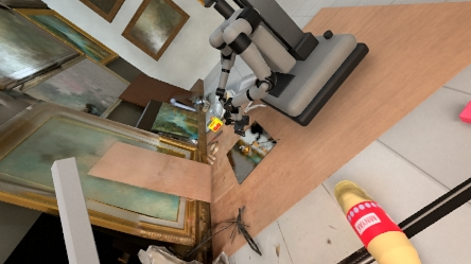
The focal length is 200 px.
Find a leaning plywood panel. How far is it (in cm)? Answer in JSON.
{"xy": [134, 160], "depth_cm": 140.4}
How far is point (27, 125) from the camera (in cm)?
128.1
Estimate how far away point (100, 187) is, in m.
1.16
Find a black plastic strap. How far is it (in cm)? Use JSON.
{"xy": [243, 230], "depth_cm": 98.6}
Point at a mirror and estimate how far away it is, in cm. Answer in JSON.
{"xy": [242, 163], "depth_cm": 131.7}
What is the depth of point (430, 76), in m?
0.74
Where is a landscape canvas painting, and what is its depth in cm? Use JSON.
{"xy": [189, 122], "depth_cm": 218.8}
